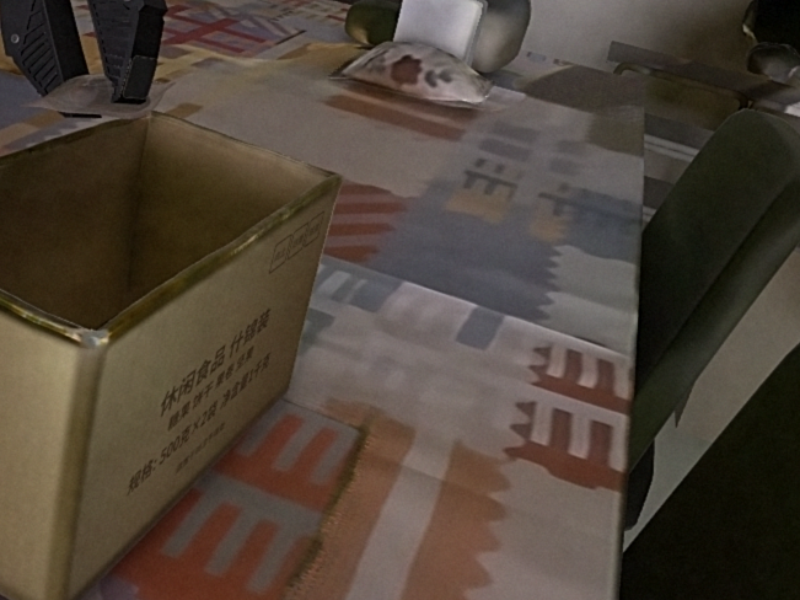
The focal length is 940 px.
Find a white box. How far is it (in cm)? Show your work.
Location: (451, 31)
Opposite edges: (400, 12), (479, 33)
Apparent span = sqrt((479 - 400)^2 + (33 - 12)^2) = 82 px
Actual span: about 11.9 cm
Depth = focal length * actual span / apparent span = 940 * 11.9 / 82 = 136.4 cm
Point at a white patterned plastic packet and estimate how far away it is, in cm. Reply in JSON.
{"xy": [408, 63], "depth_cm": 128.1}
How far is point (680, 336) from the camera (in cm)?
91.7
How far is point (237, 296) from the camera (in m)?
0.47
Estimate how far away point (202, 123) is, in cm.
104.6
